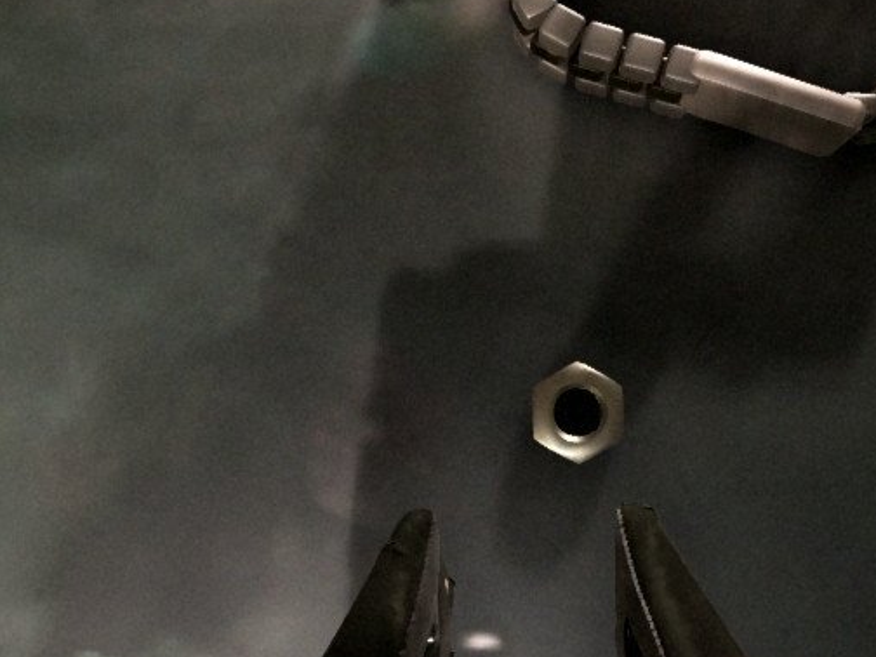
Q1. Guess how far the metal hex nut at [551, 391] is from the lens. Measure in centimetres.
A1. around 12.3 centimeters

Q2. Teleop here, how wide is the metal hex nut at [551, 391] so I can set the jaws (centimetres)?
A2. around 1.5 centimeters

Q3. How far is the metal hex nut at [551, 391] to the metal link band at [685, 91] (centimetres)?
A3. around 5.5 centimeters

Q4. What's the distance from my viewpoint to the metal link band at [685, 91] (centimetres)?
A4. around 12.2 centimeters

